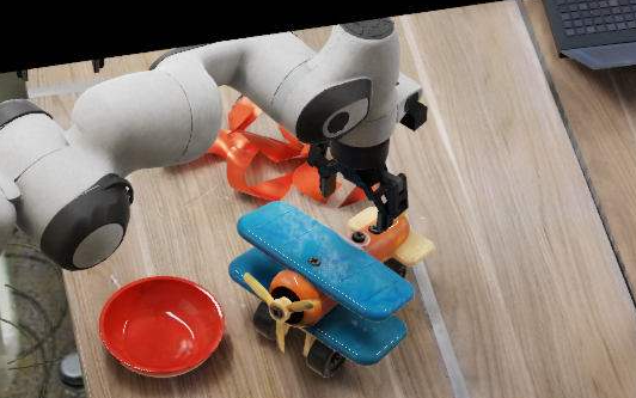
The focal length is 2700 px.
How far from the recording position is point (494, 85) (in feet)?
12.720

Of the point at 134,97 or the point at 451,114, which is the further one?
the point at 451,114

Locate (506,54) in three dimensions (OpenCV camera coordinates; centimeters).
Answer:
(27.3, -21.0, 392.1)

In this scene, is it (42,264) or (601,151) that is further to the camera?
(42,264)

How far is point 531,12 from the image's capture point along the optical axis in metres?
4.037

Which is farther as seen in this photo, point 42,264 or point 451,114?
point 42,264

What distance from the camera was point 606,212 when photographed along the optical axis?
376.6cm

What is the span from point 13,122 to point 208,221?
72.6 cm

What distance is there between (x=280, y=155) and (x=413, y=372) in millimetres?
409

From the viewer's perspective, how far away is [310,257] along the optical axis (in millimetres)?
3446

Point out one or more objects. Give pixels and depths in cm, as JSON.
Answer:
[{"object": "red bowl", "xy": [171, 317], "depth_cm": 356.2}, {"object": "toy airplane", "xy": [298, 282], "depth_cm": 342.1}]

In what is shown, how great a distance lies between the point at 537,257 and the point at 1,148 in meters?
0.944

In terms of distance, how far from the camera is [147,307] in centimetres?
356.4

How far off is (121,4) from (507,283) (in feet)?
6.987

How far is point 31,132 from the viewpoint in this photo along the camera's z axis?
2.987 meters

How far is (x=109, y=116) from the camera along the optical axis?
2.965 m

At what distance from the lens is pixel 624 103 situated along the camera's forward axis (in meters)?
3.911

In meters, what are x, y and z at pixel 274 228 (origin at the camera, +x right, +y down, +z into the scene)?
(-0.056, 0.038, 3.480)
